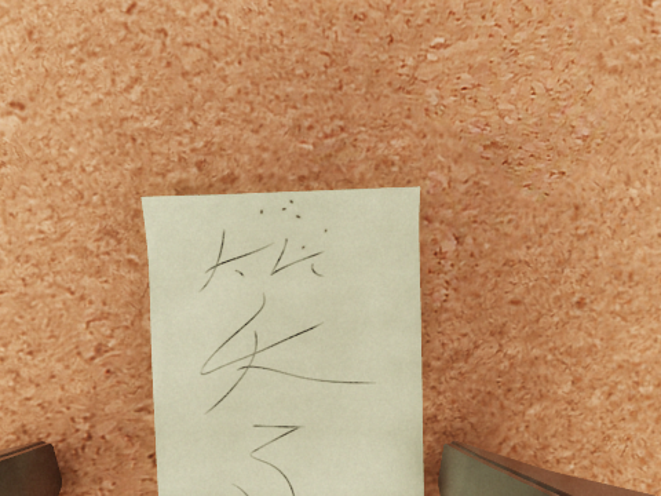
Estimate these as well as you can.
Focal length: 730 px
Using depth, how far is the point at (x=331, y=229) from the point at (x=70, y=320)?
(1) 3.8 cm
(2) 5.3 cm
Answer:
2
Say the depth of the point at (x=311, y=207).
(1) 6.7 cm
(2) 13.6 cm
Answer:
2
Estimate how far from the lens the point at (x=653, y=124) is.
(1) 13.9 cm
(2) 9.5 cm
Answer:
1
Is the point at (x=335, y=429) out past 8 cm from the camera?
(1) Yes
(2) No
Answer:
1
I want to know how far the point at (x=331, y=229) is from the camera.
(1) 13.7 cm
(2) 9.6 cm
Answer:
1
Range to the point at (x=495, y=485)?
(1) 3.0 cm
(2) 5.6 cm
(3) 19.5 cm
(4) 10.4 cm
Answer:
4
